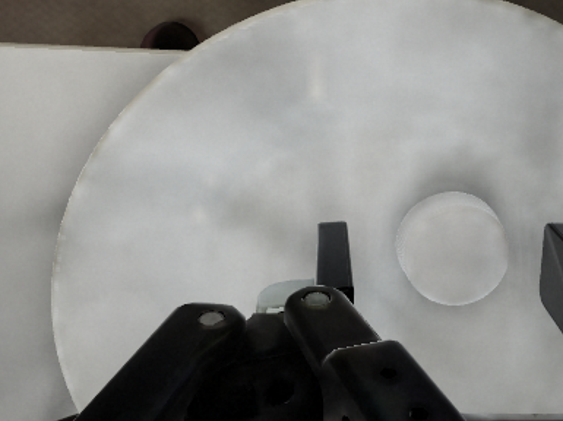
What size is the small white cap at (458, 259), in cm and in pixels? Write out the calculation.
Real size ≈ 3.0 cm
Edges: (427, 197), (478, 299)
Apparent size = √((478 − 427)² + (299 − 197)²) = 114 px
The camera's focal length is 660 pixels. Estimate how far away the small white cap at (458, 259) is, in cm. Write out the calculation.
Distance = focal length × real size ÷ apparent size = 660 × 3.0 ÷ 114 = 17.4 cm
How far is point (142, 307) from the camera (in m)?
0.18
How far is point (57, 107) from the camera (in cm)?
17.8
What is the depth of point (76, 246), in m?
0.16
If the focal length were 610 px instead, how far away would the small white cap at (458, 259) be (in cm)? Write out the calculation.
Distance = focal length × real size ÷ apparent size = 610 × 3.0 ÷ 114 = 16.1 cm
